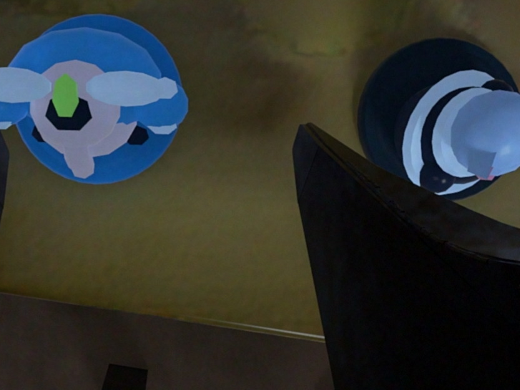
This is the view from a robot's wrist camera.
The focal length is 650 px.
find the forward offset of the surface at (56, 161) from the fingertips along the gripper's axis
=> Approx. 0.7 centimetres.
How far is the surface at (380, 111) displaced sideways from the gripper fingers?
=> 6.1 centimetres to the right.
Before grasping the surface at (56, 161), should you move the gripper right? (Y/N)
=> N.
